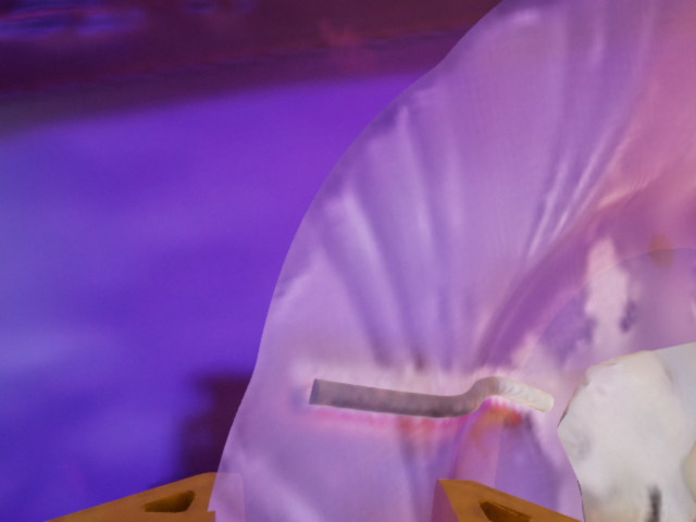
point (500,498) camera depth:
81 mm
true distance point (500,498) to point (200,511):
38 mm
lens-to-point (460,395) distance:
96 mm
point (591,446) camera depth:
110 mm
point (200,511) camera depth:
75 mm
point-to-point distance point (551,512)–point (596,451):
38 mm
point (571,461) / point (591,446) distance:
5 mm
